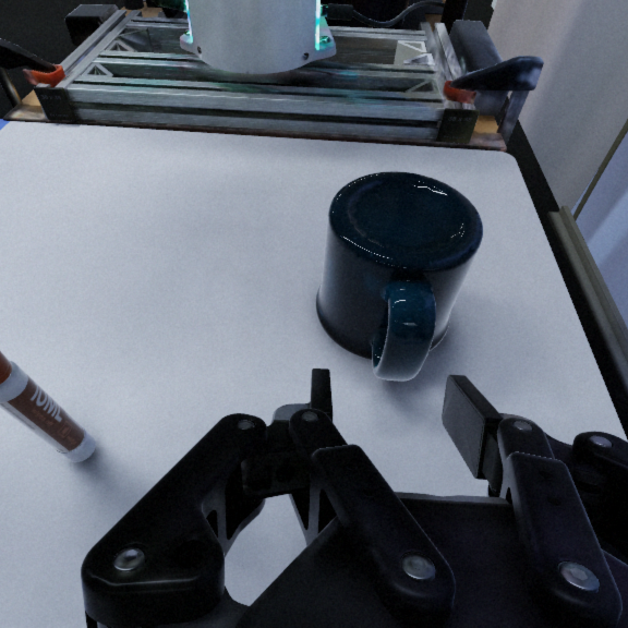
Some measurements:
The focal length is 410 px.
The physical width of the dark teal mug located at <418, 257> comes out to 90 millimetres.
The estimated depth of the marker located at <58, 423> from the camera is 214 millimetres.
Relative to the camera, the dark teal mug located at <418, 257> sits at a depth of 227 millimetres.
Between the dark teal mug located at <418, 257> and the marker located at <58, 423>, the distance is 213 millimetres.
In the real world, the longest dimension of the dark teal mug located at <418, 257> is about 130 millimetres.
